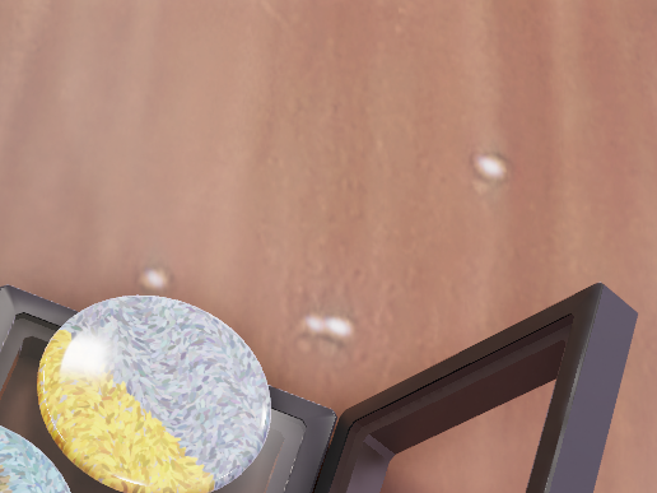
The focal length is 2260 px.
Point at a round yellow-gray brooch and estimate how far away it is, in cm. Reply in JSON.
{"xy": [175, 436], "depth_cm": 41.1}
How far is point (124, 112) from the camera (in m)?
0.47
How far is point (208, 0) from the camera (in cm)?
48.7
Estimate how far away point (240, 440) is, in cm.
41.4
